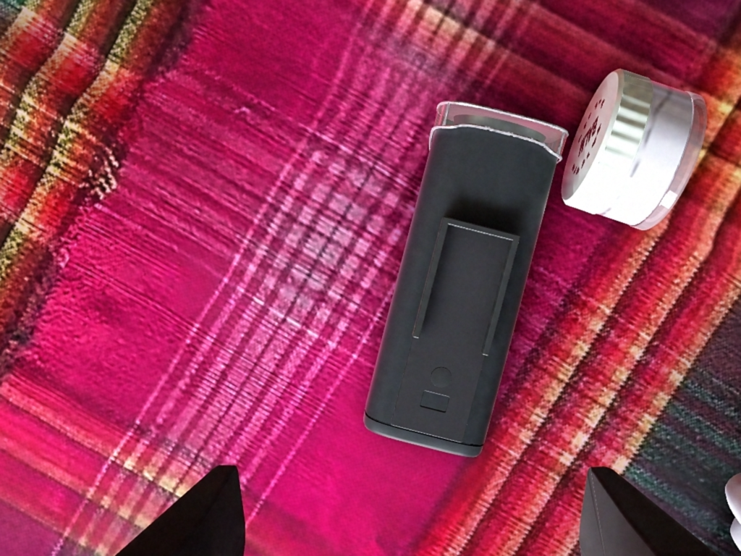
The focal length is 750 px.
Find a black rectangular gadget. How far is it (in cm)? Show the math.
Location: (428, 378)
Opposite edges: (419, 445), (505, 110)
Span in the image = √((505 - 419)² + (445 - 110)²) = 346 px
True span ≈ 6.6 cm
Depth = focal length × true span / span in the image = 750 × 6.6 / 346 = 14.3 cm
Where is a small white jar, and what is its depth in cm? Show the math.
Location: (680, 129)
Opposite edges: (631, 226), (686, 91)
Span in the image = √((686 - 631)² + (226 - 91)²) = 146 px
True span ≈ 2.7 cm
Depth = focal length × true span / span in the image = 750 × 2.7 / 146 = 13.9 cm
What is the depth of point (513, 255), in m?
0.140
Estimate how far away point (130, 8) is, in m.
0.163
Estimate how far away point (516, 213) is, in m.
0.143
